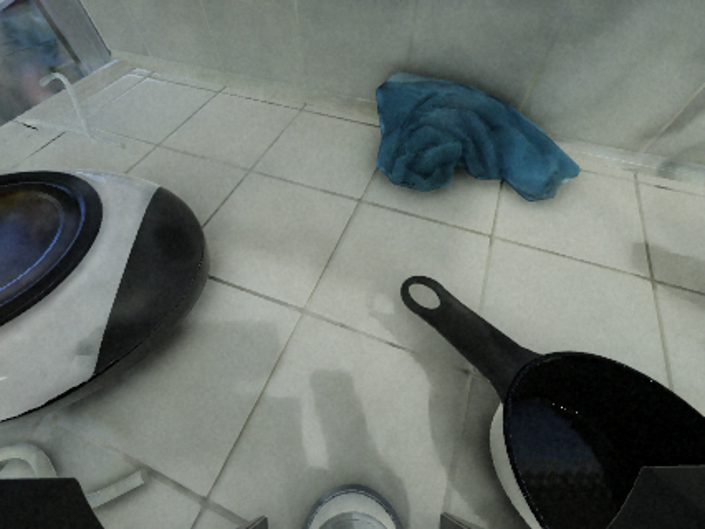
(1) How far is the small black cup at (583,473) from where the fingertips are?
Solution: 121 mm
(2) How far is the blue cloth at (523,156) from where the fingertips are?
Solution: 284 mm
(3) How far is pixel (416,247) from where the fingertips are?
Solution: 173 mm
